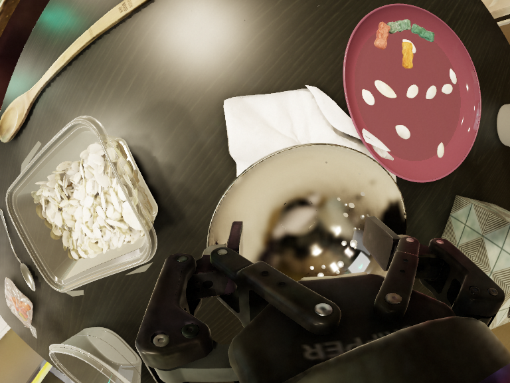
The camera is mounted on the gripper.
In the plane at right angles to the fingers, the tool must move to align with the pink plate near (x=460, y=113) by 8.2 inches right and 4.0 inches up.
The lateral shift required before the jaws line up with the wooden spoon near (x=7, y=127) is 15.2 inches left.
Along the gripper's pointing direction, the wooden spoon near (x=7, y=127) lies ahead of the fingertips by 2.6 inches.
